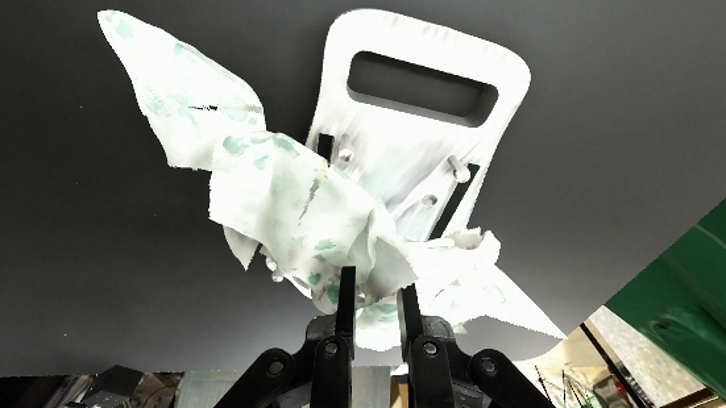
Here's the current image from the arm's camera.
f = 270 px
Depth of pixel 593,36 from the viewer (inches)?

Around 6.9 in.

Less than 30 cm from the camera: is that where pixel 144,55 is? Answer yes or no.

Yes.

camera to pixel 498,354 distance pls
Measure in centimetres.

Around 8.9 cm.

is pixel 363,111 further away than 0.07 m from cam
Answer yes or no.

Yes.

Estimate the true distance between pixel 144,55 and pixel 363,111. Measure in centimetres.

Around 11.3 cm.

